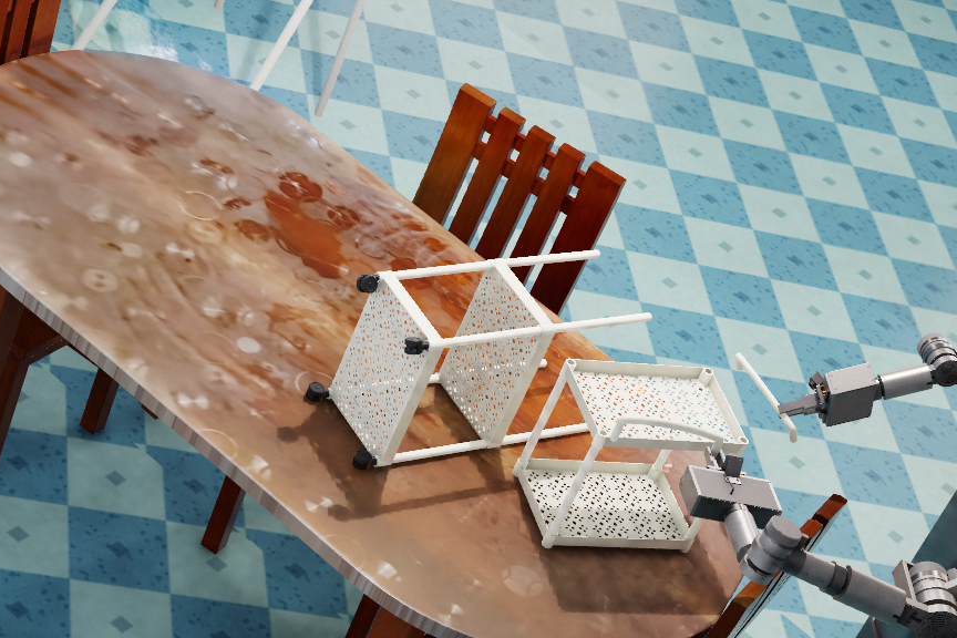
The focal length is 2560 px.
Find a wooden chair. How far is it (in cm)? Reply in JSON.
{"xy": [579, 233], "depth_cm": 522.0}
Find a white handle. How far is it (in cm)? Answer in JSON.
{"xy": [739, 361], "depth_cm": 465.4}
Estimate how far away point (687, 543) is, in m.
4.668
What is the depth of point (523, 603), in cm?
444.1
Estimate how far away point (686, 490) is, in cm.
420.4
